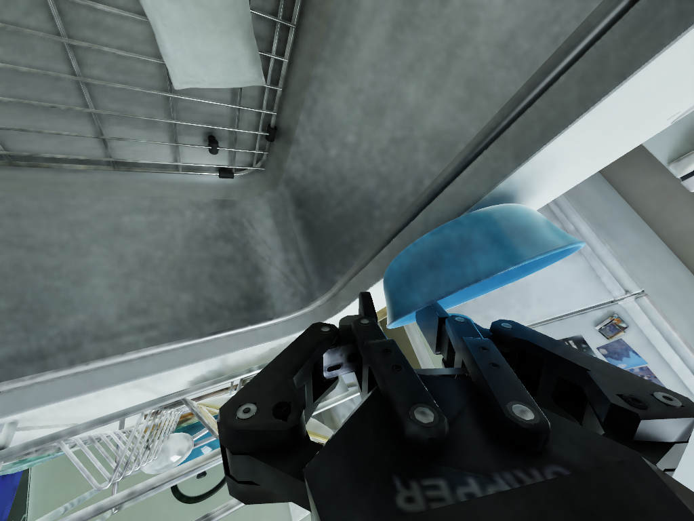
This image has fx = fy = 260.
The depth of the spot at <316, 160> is 0.264 m.
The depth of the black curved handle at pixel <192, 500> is 0.714 m.
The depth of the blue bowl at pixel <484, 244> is 0.118 m.
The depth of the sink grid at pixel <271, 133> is 0.304 m.
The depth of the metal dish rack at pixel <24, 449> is 0.197 m.
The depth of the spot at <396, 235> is 0.197 m.
